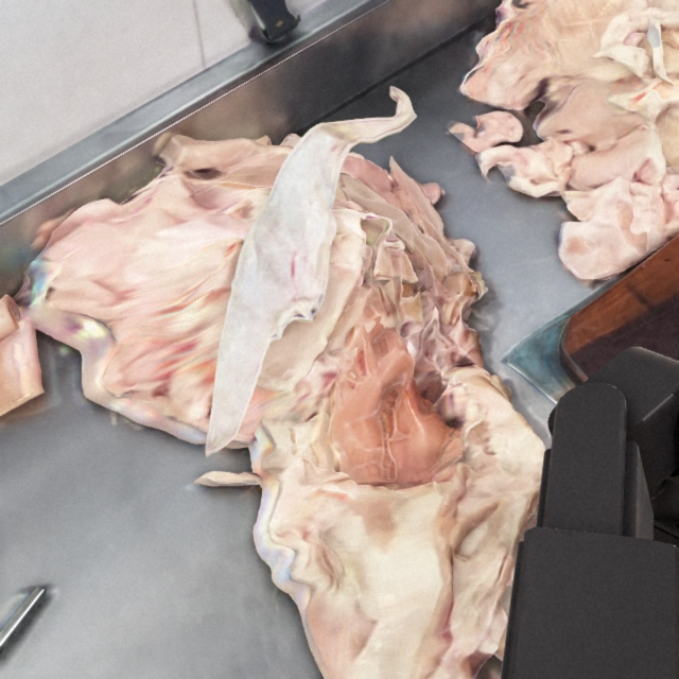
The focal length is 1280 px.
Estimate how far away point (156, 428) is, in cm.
109.7
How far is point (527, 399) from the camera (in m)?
1.11
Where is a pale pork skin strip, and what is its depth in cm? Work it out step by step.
Location: (293, 205)
Opposite edges: (243, 242), (326, 285)
Span in pixels = sqrt((326 - 243)^2 + (285 - 242)^2) = 93 px
Real span ≈ 7.5 cm
Distance = focal length * real span / span in pixels = 1280 * 7.5 / 93 = 103.2 cm
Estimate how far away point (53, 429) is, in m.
1.10
